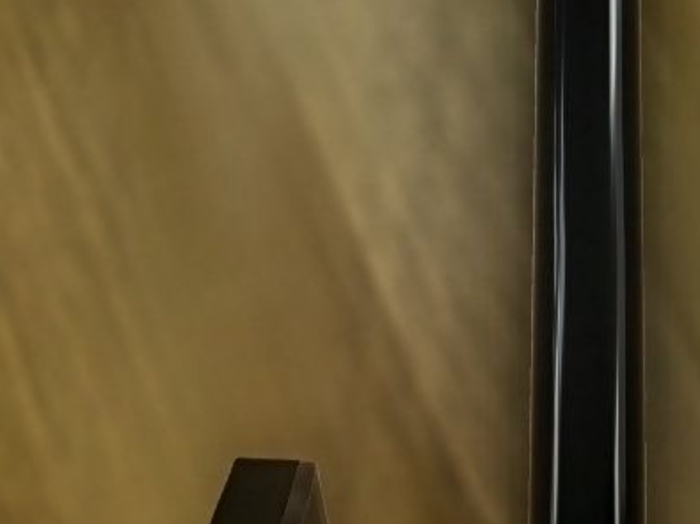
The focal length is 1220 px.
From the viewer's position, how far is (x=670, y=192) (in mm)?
126

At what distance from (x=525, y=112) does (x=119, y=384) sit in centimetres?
5.4

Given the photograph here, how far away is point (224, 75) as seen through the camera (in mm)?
140

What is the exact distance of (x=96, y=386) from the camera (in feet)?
0.453

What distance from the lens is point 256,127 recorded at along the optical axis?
13.8cm

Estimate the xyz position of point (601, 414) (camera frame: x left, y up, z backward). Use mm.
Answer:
(-24, -14, -113)

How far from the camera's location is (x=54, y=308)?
0.462 ft

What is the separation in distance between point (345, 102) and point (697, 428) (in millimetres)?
52

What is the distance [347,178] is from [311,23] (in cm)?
1.8

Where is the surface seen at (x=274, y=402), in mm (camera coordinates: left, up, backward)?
(8, -15, -133)

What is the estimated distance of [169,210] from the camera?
0.139 m

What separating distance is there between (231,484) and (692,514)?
5.2 cm

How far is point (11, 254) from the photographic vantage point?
0.143m

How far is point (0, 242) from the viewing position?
0.144 m

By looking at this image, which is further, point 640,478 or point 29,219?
point 29,219

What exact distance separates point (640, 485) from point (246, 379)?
4.5 centimetres

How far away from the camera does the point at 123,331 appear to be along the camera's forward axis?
138 mm

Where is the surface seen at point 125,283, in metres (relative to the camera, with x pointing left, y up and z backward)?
(0.025, -0.002, -0.139)
